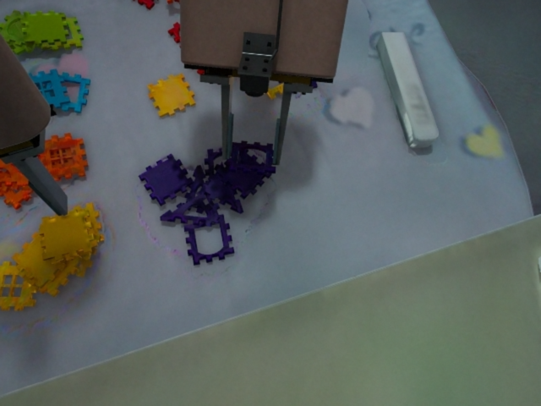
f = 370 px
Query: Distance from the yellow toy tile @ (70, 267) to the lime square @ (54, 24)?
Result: Around 31.1 cm.
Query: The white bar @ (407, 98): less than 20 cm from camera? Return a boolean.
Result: false
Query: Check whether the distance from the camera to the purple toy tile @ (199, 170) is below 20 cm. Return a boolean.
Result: false
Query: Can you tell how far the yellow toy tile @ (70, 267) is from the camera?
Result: Somewhere near 38.8 cm.
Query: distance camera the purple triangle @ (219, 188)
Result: About 42.2 cm from the camera.
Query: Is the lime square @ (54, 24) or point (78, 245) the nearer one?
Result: The closer one is point (78, 245).
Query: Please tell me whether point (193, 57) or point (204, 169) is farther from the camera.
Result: Point (204, 169), it's more distant.
